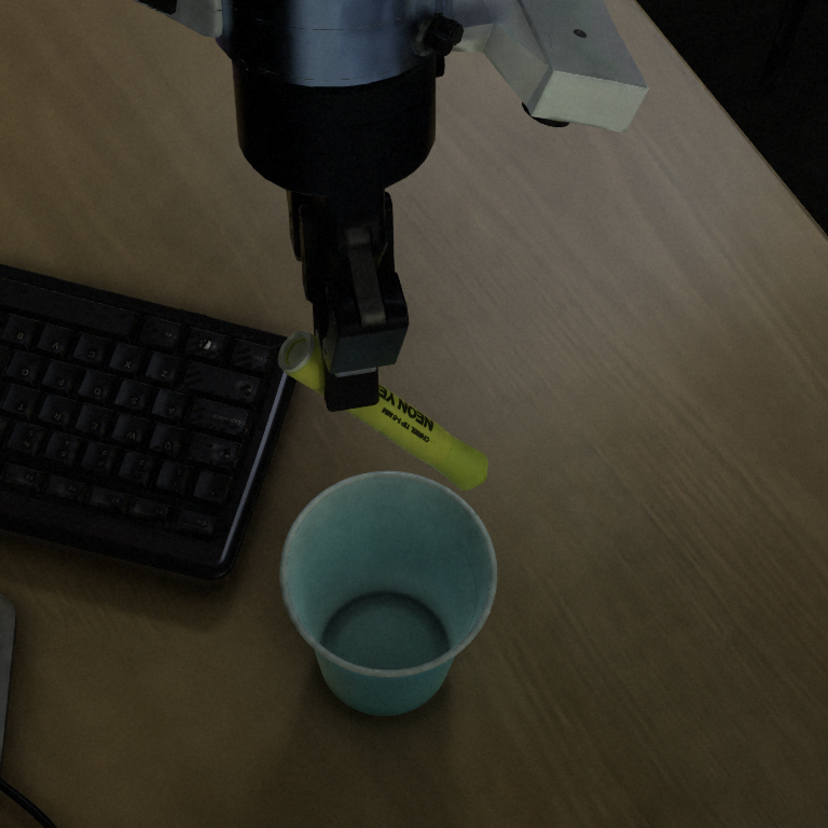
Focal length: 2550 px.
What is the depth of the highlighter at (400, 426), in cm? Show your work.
True size: about 1.7 cm
Edge pixels: (391, 440), (413, 407)
Size in the image = sqrt((413 - 391)^2 + (440 - 407)^2) = 40 px
Depth = focal length * true size / size in the image = 2550 * 1.7 / 40 = 108.4 cm
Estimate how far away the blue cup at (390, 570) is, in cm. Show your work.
True size: about 10.6 cm
Edge pixels: (321, 669), (448, 488)
Size in the image = sqrt((448 - 321)^2 + (669 - 488)^2) = 221 px
Depth = focal length * true size / size in the image = 2550 * 10.6 / 221 = 122.3 cm
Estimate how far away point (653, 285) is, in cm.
131.6
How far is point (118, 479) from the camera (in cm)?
123.8
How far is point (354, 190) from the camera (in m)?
0.925
